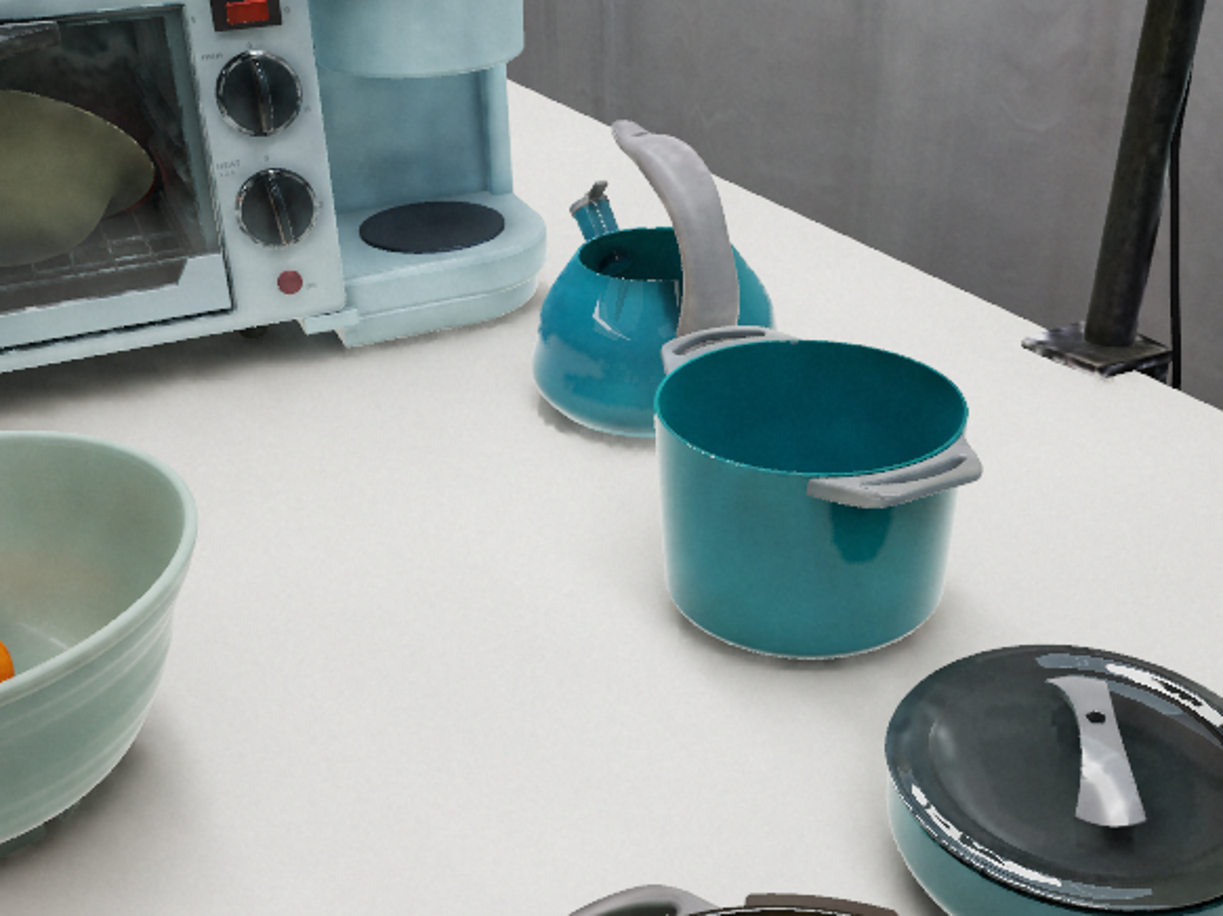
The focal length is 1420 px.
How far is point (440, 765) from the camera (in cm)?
46.6
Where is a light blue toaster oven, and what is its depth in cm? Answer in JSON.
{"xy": [209, 95], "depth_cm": 66.5}
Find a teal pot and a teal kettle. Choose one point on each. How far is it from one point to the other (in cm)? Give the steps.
Teal pot: pixel (784, 456), depth ≈ 58.4 cm
Teal kettle: pixel (583, 362), depth ≈ 65.4 cm
Difference across the image ≈ 9.7 cm
Depth difference = 65.4 - 58.4 = 7.0 cm
Straight-line distance = sqrt(difference across the image^2 + depth difference^2) = sqrt(9.7^2 + 7.0^2) = 12.0 cm
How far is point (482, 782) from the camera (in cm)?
45.8
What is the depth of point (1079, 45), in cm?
100.2
